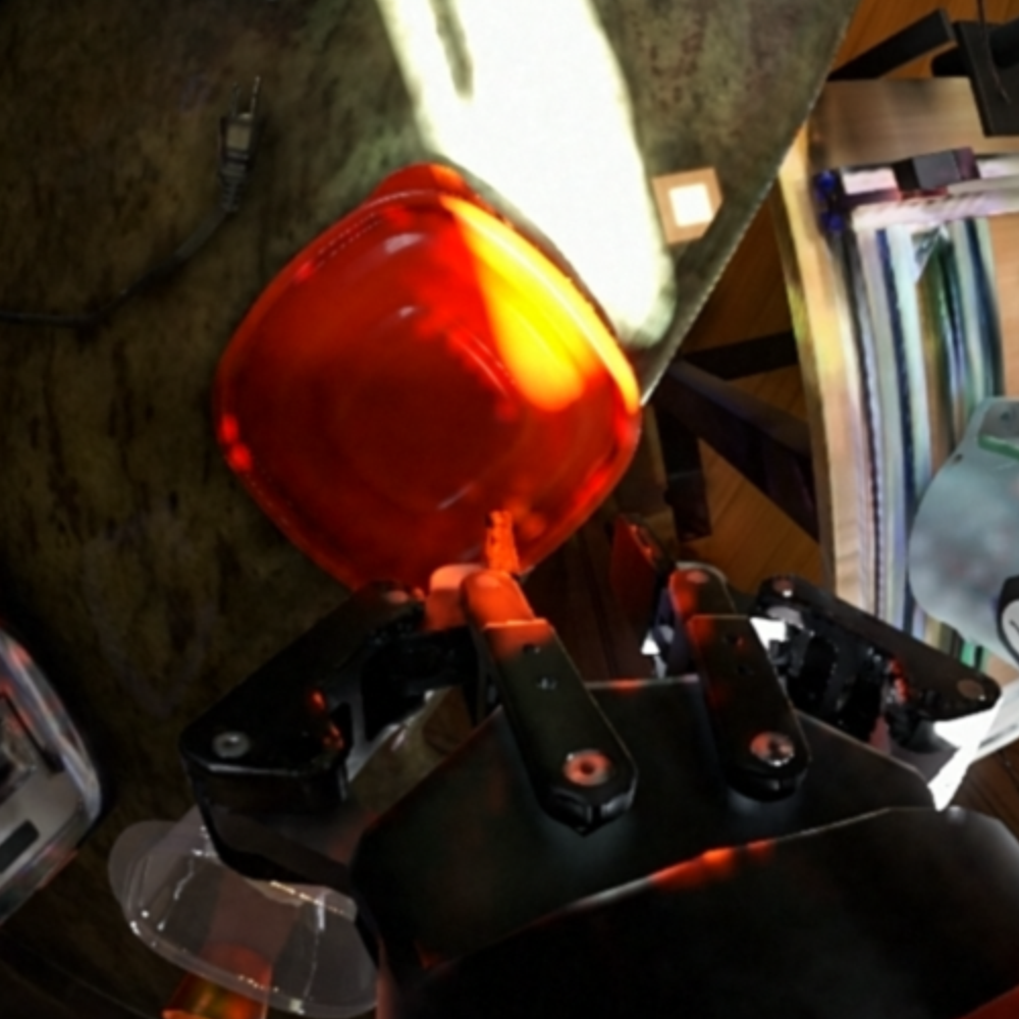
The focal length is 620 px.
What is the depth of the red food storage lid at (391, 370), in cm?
25.0
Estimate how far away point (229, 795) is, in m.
0.07
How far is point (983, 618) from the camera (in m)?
0.27
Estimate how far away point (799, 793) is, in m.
0.07
